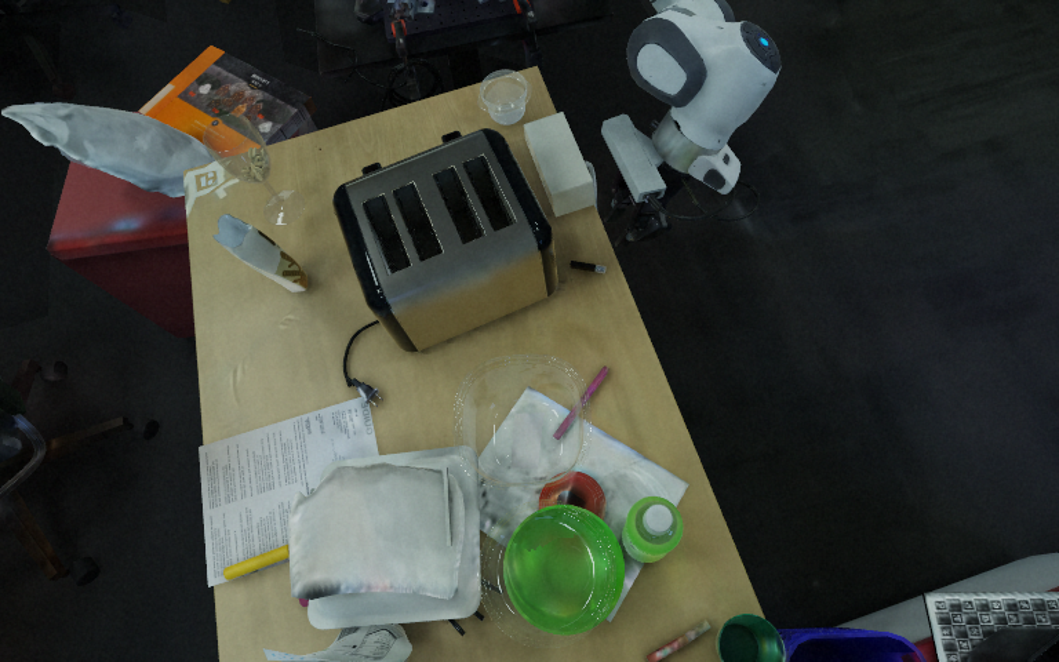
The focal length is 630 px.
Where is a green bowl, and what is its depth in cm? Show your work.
Position in the image: (556, 579)
Edges: (477, 573), (616, 573)
Size in the image = 616 − 477 = 139 px
Real size ≈ 17.4 cm
Depth = focal length × real size ÷ size in the image = 630 × 17.4 ÷ 139 = 78.9 cm
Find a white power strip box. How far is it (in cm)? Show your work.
Position in the image: (560, 163)
Edges: (542, 118), (578, 209)
Size in the image = √((578 − 542)² + (209 − 118)²) = 98 px
Real size ≈ 18.2 cm
Depth = focal length × real size ÷ size in the image = 630 × 18.2 ÷ 98 = 117.0 cm
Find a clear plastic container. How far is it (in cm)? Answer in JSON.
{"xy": [513, 403], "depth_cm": 98.1}
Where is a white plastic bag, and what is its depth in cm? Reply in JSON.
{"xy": [153, 142], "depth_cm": 131.7}
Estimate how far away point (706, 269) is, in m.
1.881
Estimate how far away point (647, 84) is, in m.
0.793
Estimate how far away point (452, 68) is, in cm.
152.2
